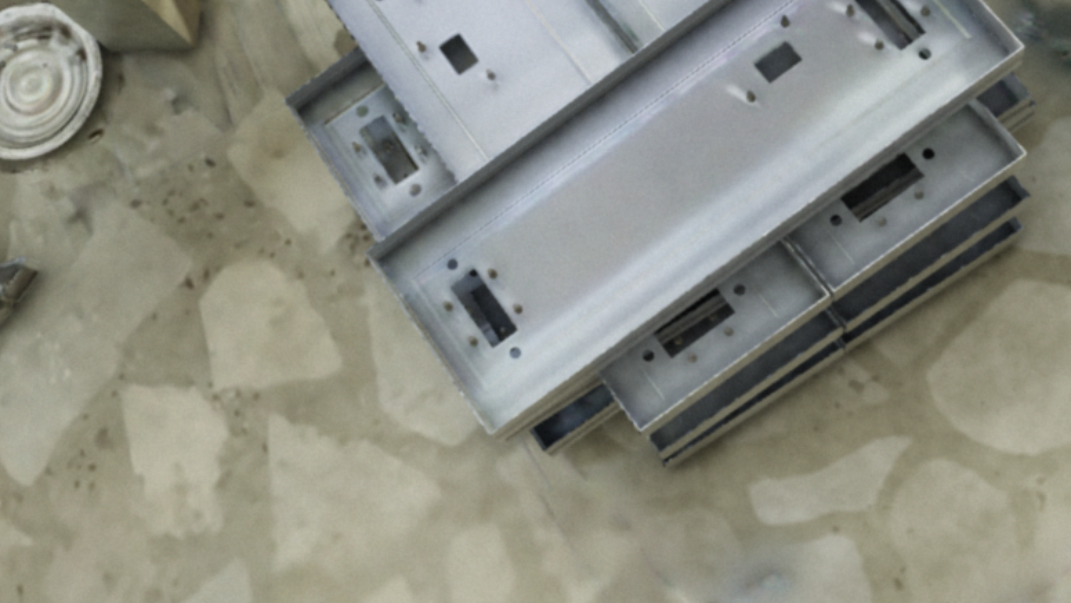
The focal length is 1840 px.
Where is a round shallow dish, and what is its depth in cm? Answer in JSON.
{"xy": [67, 64], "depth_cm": 141.8}
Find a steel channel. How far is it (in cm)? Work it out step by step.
Location: (670, 147)
Opposite edges: (626, 60), (764, 250)
Apparent size = √((764 - 626)² + (250 - 60)²) = 235 px
Physical size ≈ 14.3 cm
Distance from the camera = focal length · physical size / apparent size = 1840 · 14.3 / 235 = 112.0 cm
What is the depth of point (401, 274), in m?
1.137
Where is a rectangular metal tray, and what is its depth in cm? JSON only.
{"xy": [523, 79], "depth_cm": 118.4}
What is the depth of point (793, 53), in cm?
113.9
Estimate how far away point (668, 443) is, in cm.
114.4
